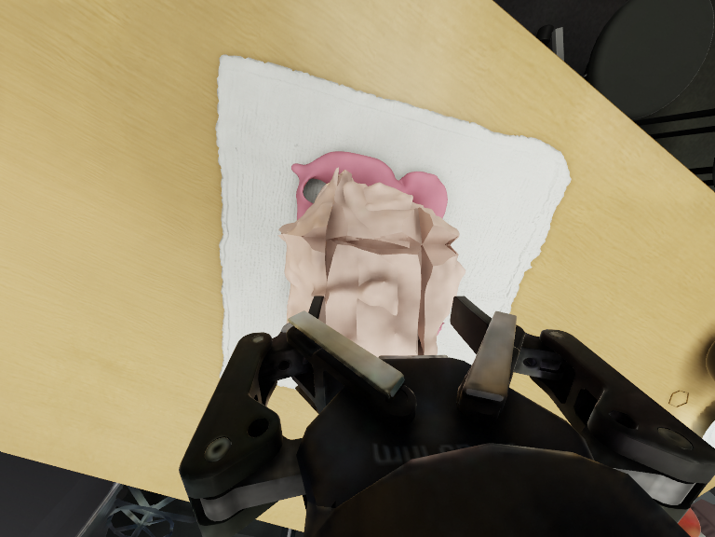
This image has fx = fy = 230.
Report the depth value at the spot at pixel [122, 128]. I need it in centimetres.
It's about 25.6 centimetres away.
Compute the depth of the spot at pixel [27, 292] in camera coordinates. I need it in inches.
The camera is 12.4 inches from the spot at pixel [27, 292].
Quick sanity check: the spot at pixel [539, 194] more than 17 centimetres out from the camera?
Yep.
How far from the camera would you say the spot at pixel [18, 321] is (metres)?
0.328 metres, roughly.
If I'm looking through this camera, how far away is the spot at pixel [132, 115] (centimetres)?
About 25.3 centimetres.
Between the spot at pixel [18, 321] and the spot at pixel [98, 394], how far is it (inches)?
5.9 inches or so.
